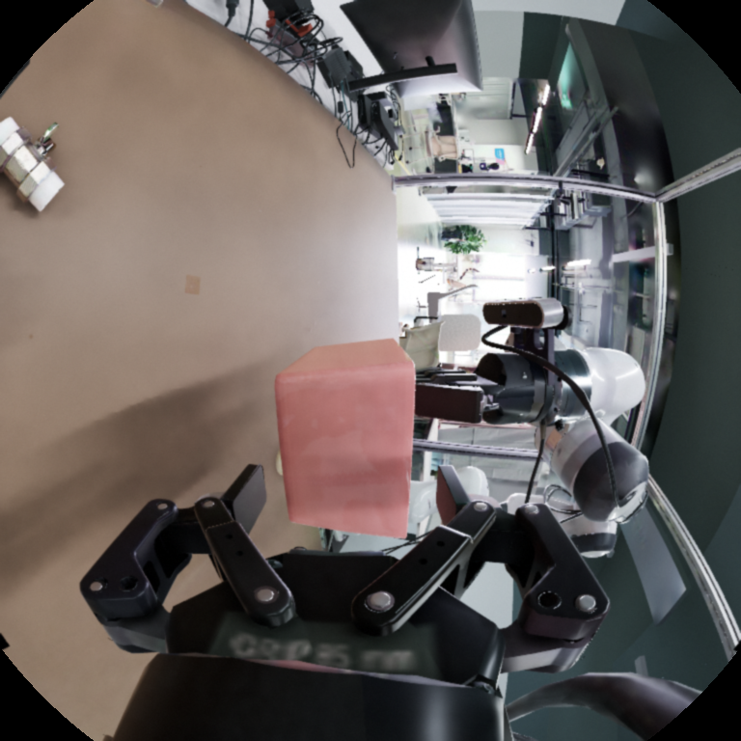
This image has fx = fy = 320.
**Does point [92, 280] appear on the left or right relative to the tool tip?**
left

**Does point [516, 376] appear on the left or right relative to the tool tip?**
right

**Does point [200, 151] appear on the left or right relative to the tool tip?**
left

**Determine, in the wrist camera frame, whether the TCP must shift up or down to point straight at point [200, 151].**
up

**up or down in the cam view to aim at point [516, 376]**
up

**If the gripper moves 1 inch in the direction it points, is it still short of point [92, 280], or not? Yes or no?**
yes

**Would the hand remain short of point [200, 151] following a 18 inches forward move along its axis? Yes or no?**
no

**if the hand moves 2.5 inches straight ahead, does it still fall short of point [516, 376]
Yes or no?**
yes

